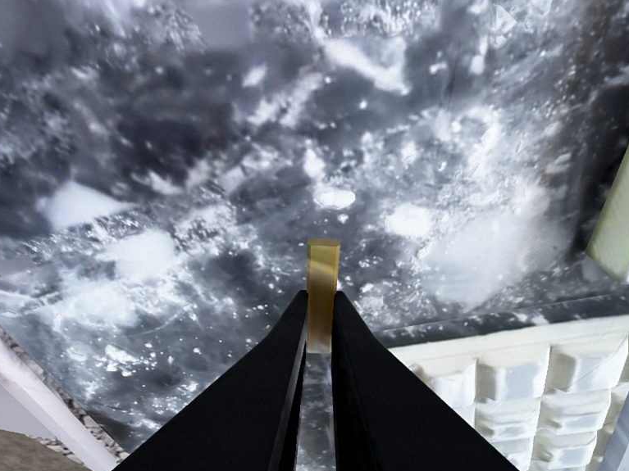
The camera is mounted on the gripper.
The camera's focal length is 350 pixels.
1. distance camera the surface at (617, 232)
12.8cm
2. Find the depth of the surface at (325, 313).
11.1cm
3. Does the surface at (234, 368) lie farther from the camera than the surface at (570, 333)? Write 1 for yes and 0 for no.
0
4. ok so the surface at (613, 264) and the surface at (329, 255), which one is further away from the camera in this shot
the surface at (613, 264)
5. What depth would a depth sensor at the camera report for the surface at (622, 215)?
12.6cm
